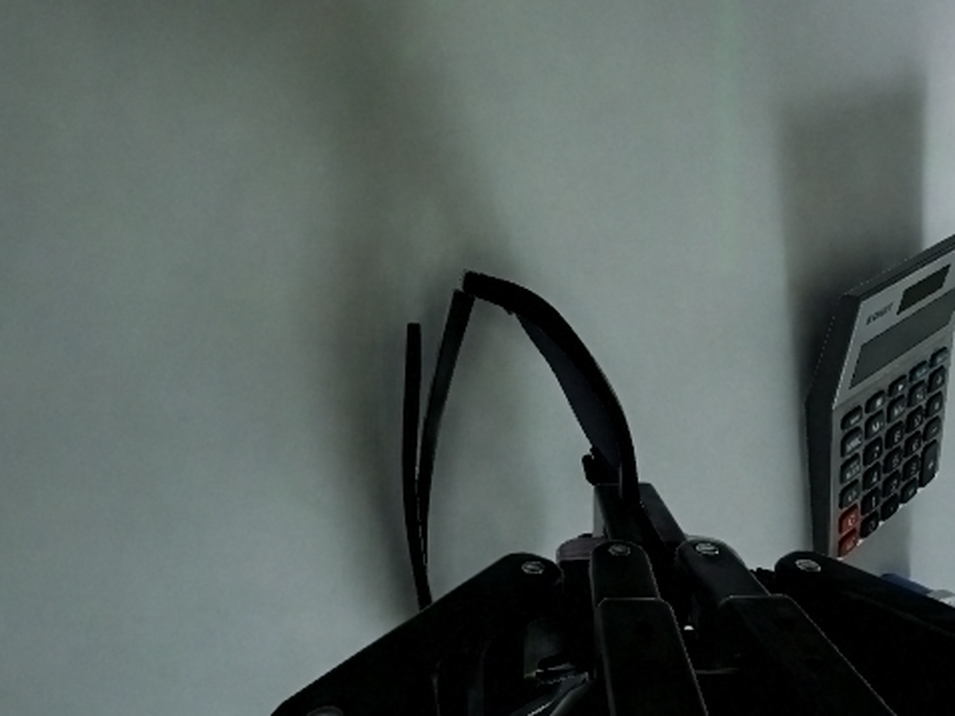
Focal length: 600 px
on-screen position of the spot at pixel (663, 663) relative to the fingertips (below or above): below
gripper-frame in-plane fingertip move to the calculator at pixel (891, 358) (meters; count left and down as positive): -0.134, -0.025
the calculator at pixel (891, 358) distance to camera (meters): 0.259
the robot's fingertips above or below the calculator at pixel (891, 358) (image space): below
